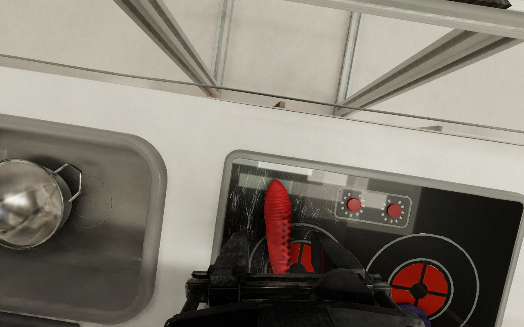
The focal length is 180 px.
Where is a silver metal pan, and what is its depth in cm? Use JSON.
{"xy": [47, 205], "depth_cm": 22.5}
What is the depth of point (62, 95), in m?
0.166
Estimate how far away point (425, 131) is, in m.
0.165
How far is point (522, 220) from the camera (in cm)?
16.5
